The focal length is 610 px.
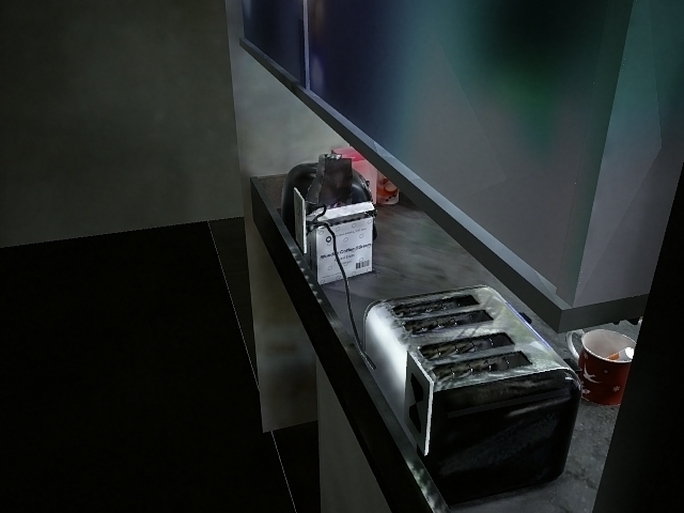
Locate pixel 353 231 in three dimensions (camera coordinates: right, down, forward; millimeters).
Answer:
(25, -57, 1368)

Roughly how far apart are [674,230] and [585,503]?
618 millimetres

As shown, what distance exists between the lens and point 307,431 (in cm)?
217.9

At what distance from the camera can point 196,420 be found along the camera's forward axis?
223.3cm

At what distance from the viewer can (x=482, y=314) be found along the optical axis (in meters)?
0.949

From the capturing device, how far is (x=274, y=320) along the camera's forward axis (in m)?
1.976

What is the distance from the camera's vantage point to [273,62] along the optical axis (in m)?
1.233

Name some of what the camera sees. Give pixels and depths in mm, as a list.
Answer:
- outlet (298, 226): 1200 mm

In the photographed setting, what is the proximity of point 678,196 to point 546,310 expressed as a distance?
0.365 feet

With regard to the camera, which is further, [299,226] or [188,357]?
[188,357]

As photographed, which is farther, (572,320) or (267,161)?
(267,161)

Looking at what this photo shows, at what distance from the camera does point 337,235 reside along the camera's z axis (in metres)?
1.351

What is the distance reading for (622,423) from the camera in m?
0.430

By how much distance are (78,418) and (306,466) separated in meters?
0.889

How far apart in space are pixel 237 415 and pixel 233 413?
0.84 inches

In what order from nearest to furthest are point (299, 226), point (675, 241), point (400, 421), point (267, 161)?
point (675, 241), point (400, 421), point (299, 226), point (267, 161)

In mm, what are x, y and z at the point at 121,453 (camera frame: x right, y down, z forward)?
(-761, 680, 2091)

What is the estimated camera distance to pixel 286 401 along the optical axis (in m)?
2.144
